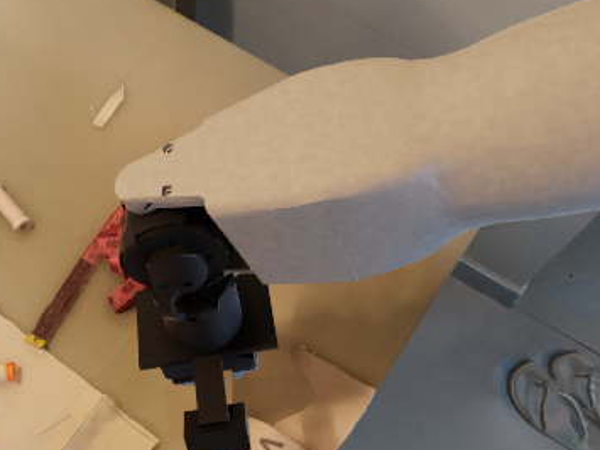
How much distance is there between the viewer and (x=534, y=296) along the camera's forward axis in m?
1.638

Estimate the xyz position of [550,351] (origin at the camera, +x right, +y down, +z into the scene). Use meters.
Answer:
(0.519, 0.265, 1.587)

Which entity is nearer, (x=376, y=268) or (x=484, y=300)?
(x=376, y=268)

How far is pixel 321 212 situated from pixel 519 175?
9.5 centimetres

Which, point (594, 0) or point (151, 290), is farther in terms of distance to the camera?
point (151, 290)

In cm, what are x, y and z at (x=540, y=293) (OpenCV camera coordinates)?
(51.4, 15.0, 164.3)

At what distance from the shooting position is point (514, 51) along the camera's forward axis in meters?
0.364

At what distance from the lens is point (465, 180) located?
36.8 centimetres

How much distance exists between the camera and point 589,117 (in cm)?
34.6

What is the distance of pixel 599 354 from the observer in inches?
62.75

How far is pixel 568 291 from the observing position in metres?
1.651

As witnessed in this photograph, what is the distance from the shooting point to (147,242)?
1.338 ft

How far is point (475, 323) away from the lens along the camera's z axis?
1.597m

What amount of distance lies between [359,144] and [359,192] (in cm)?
2.5

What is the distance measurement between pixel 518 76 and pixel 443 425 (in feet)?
4.086

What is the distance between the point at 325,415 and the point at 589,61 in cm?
42.7

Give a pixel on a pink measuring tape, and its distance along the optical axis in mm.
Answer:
(65, 295), 701 mm

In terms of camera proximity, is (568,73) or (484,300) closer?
(568,73)
